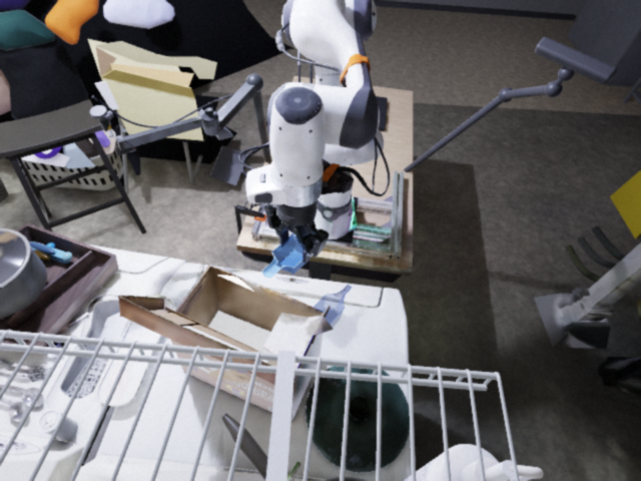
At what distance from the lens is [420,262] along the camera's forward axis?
243.9 cm

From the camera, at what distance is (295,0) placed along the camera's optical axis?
2.644 ft

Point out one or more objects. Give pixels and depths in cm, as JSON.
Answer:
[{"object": "black stool", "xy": [24, 131], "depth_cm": 186.8}, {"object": "gray pot", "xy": [34, 279], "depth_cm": 100.0}]

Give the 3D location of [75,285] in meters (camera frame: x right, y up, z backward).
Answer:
(-0.656, -0.119, -1.102)

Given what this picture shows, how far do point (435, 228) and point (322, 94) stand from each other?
2.084 m

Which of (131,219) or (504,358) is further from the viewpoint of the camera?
(131,219)

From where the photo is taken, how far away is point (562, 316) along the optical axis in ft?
7.065

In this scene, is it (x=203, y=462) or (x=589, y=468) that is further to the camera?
(x=589, y=468)

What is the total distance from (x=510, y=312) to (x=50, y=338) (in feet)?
7.684

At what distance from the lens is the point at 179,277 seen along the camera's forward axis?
3.914ft

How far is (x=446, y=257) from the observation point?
2.478m

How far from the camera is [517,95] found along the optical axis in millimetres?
1169

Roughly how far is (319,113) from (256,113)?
73.7 centimetres

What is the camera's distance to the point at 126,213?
8.179 ft

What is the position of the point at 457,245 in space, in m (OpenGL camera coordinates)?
(0.845, -0.028, -2.543)

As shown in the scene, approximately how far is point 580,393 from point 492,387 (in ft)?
1.444

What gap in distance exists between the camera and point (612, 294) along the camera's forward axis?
1934 mm

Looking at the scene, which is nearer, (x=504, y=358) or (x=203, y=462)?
(x=203, y=462)
